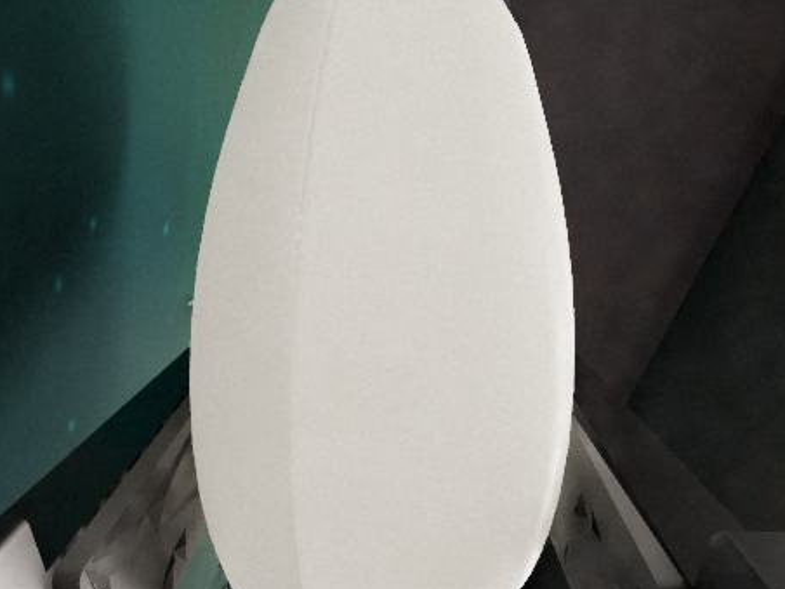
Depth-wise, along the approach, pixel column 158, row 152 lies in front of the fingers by 9.8 centimeters.
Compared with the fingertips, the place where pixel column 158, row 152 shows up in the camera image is higher.
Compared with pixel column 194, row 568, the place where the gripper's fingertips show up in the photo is higher.
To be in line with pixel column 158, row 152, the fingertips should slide 6.6 centimeters to the left.
